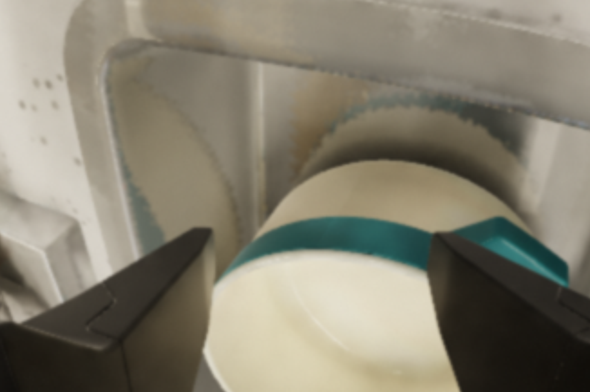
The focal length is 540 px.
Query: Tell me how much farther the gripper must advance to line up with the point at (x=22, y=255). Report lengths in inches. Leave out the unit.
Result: 1.8
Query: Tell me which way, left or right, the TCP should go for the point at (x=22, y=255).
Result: left
